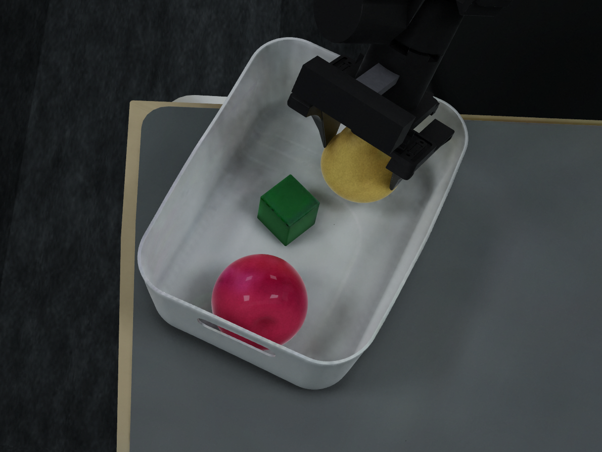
<question>Estimate depth: the green cube @ <277, 205>.</question>
<answer>1.045 meters</answer>
<question>Tell me if pixel <179, 78> is nearer to the camera than 1 meter.</question>
<answer>no</answer>
<question>Camera distance of pixel <489, 281>?</question>
<answer>1.081 meters</answer>
